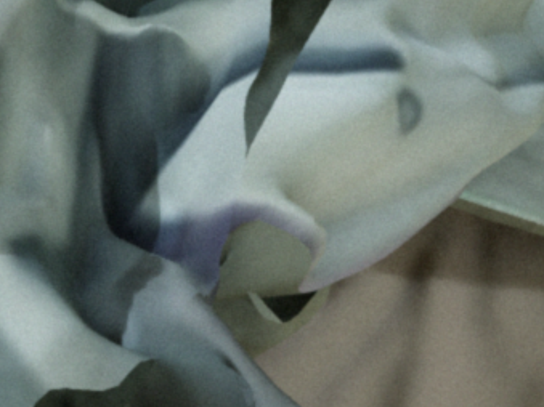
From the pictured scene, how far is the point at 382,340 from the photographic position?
1.026 feet

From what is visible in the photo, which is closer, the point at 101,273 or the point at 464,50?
the point at 101,273

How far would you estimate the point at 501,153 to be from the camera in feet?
0.600

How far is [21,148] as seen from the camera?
13.1cm

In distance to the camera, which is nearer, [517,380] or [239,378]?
[239,378]

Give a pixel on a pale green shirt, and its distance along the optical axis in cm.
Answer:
(90, 322), 12.2 cm

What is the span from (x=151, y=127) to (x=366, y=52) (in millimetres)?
57

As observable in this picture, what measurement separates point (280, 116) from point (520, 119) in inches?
2.94

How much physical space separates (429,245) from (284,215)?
221 mm

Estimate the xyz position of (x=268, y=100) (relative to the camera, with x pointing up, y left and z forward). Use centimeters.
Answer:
(4.7, 0.2, 27.8)

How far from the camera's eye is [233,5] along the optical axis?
15.5 centimetres

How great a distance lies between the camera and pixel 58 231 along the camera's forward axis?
0.127 metres

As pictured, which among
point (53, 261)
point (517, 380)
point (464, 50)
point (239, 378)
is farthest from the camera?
point (517, 380)

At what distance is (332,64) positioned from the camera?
0.484ft

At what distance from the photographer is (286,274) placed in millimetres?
137

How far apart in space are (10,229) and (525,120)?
0.135m

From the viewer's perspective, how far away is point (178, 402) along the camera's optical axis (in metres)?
0.092

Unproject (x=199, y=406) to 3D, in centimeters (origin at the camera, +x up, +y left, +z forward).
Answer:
(-3.2, 1.1, 9.2)
